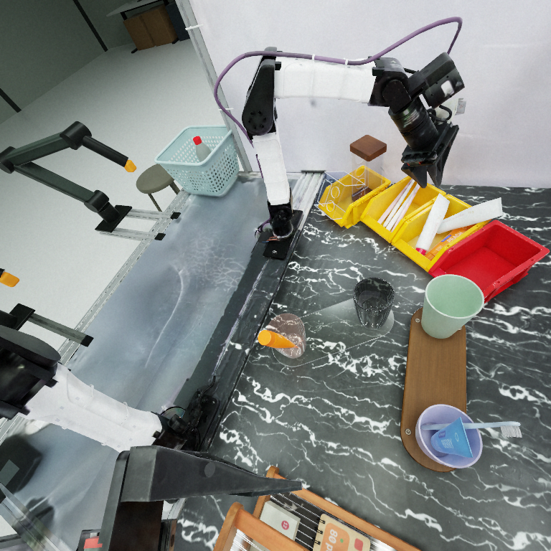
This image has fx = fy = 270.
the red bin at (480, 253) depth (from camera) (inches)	26.1
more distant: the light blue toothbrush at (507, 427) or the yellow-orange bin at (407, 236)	yellow-orange bin
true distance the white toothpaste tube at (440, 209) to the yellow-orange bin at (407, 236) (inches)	3.8
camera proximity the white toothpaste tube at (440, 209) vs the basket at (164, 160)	white toothpaste tube
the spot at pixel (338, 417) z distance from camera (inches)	21.6
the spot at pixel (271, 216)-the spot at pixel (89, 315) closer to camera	spot at pixel (271, 216)
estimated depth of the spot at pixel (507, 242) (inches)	24.0
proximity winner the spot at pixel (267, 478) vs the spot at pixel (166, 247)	spot at pixel (267, 478)
